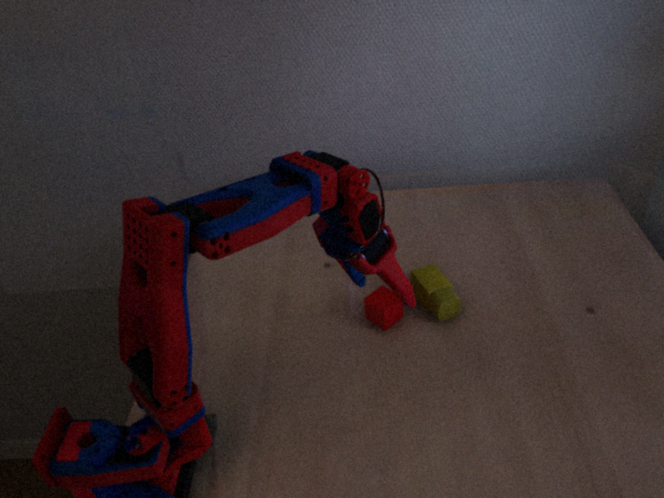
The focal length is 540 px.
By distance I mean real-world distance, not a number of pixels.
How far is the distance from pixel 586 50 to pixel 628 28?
55 mm

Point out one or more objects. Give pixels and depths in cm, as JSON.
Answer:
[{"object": "red cube", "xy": [382, 309], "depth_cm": 57.2}, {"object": "hollow yellow block", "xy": [437, 292], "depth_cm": 58.5}]

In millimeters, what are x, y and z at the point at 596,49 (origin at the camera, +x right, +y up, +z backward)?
(362, 272, -736)

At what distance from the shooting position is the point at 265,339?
59.6cm

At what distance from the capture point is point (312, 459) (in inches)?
18.77

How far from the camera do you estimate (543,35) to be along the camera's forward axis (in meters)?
0.725

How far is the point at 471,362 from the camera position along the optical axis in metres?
0.544

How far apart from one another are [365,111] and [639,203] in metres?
0.485

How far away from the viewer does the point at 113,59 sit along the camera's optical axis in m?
0.750

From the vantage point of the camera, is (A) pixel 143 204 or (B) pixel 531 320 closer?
(A) pixel 143 204

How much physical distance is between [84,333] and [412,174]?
73.2 cm

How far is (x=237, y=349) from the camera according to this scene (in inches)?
23.16

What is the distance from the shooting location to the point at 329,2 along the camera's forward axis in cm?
70.2

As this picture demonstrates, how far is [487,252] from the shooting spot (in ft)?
2.226

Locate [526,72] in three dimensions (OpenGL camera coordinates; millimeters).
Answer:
(274, 248, -756)

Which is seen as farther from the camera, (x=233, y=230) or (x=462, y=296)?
(x=462, y=296)

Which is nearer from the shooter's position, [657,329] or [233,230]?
[233,230]

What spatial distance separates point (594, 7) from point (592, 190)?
24.2cm
